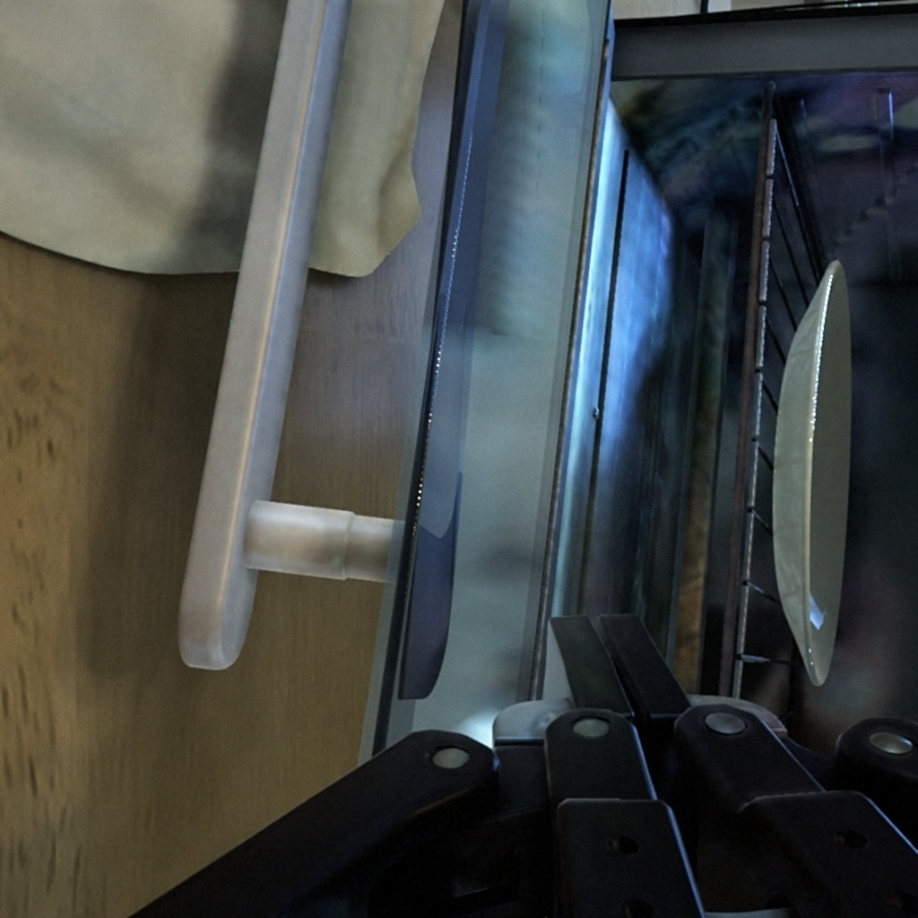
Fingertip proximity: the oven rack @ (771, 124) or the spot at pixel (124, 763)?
The spot at pixel (124, 763).

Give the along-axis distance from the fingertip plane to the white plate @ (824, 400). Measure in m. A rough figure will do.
0.28m.

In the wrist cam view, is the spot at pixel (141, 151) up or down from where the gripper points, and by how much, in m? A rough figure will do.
Up 0.09m.

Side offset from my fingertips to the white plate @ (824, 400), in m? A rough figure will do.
Right 0.16m.

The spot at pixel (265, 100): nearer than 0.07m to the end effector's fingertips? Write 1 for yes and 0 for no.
0

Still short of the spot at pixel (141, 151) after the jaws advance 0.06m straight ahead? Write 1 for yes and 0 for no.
0

